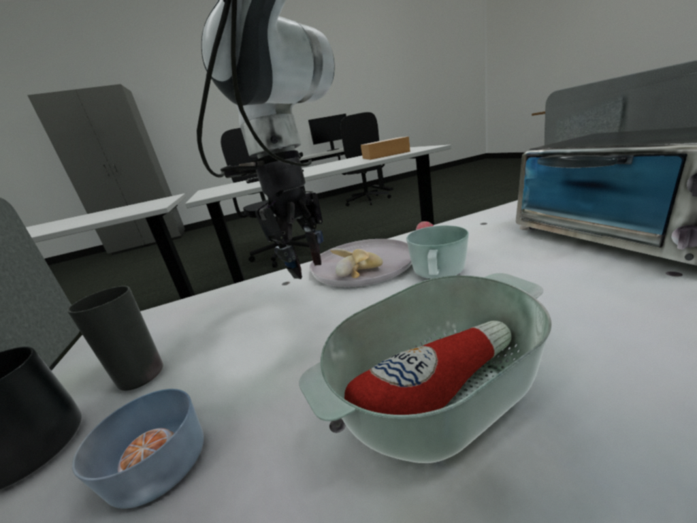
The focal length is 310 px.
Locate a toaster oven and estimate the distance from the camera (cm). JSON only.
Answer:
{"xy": [625, 180], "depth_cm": 55.2}

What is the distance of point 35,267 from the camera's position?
633mm

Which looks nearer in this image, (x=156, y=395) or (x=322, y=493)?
(x=322, y=493)

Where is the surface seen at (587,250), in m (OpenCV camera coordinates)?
(0.498, -0.022, 0.642)

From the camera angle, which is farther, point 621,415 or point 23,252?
point 23,252

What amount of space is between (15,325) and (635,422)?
90.3 centimetres

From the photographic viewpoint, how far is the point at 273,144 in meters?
0.47

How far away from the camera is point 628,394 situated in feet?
1.08

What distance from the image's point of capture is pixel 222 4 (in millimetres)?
324

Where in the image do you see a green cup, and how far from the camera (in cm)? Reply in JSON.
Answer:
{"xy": [424, 250], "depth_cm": 61.3}

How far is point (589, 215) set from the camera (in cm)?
62.0

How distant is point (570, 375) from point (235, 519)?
15.40 inches

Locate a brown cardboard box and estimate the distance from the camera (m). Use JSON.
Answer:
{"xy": [391, 146], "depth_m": 1.880}

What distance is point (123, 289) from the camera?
495 mm

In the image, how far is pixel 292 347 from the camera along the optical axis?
0.51 m

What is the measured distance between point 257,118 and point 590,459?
56.3cm

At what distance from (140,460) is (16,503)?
17.0 centimetres

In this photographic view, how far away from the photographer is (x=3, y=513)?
33.2cm

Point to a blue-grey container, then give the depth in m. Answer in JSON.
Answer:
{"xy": [175, 407], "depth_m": 0.388}

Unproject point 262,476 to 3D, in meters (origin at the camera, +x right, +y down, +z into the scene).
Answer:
(-0.089, 0.222, 0.319)

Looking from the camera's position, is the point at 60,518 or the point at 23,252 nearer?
the point at 60,518

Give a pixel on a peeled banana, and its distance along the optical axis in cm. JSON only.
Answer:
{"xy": [357, 260], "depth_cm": 70.8}
